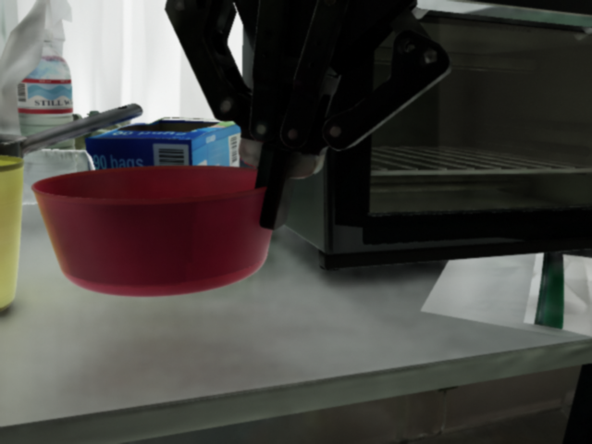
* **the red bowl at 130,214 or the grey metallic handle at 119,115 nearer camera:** The red bowl.
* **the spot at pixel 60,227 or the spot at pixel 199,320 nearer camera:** The spot at pixel 60,227.
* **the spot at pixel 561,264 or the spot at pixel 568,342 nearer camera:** The spot at pixel 568,342.
